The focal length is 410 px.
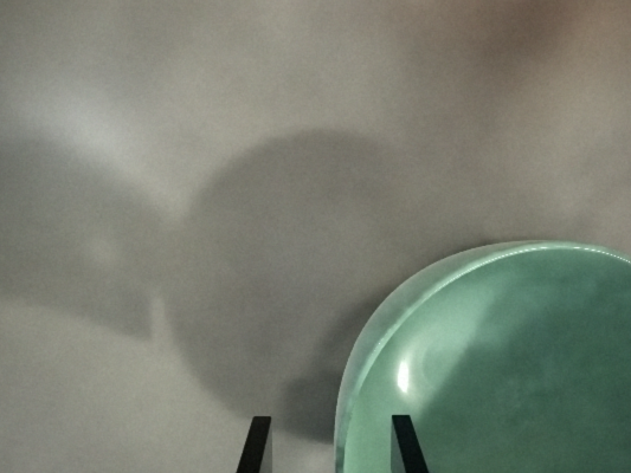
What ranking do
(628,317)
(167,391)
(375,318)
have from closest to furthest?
(375,318), (628,317), (167,391)

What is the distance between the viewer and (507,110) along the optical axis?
0.204 metres

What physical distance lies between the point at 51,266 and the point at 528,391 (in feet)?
0.804

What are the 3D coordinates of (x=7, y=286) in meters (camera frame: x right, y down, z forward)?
(-0.137, 0.022, 0.187)

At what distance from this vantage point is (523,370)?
216 mm

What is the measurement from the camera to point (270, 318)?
0.669 feet

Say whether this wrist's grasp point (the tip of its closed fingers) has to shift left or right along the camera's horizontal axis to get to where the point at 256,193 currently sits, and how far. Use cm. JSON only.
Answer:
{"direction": "left", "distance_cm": 3.3}

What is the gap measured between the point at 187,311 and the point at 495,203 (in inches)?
6.49

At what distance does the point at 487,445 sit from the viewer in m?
0.214

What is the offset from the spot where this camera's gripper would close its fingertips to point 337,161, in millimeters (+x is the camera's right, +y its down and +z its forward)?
(5, -114, 46)

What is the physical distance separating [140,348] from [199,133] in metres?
0.106

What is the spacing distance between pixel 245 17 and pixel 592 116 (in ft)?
0.599

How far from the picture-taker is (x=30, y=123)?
0.179 m

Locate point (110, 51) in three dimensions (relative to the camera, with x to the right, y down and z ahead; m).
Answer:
(-0.088, -0.080, 0.179)

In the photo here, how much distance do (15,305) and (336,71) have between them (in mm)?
181

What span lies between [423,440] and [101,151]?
0.211 meters

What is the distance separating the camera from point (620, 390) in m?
0.187

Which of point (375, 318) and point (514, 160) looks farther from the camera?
point (514, 160)

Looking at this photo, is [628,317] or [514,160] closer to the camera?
[628,317]

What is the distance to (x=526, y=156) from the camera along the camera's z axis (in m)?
0.209

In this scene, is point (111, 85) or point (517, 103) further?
point (517, 103)

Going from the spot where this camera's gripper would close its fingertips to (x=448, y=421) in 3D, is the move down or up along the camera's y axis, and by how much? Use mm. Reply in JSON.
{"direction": "down", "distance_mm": 22}

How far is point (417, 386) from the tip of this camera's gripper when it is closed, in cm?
7.9

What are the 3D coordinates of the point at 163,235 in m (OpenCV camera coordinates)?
(-0.070, 0.000, 0.192)

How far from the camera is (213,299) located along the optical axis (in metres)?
0.199

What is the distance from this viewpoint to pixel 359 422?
0.189 metres

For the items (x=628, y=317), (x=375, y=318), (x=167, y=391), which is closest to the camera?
(x=375, y=318)
